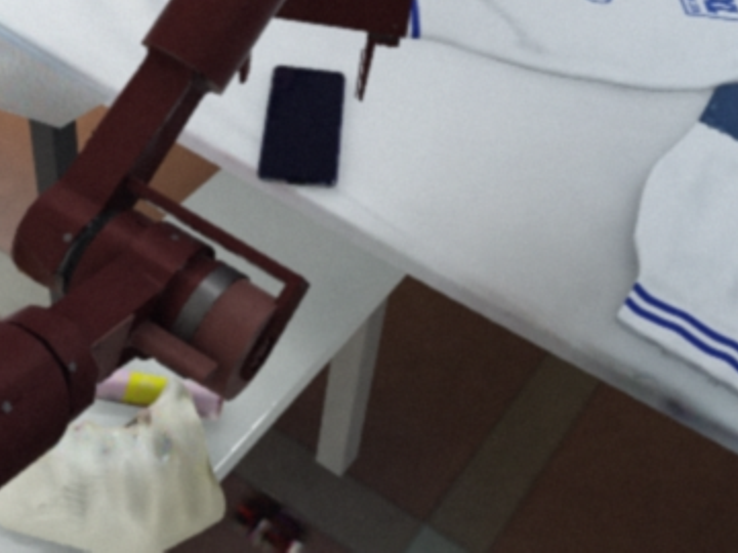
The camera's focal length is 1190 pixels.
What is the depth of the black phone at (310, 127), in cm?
112.9
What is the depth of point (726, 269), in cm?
107.1
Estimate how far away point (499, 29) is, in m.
1.279
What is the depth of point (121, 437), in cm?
108.9
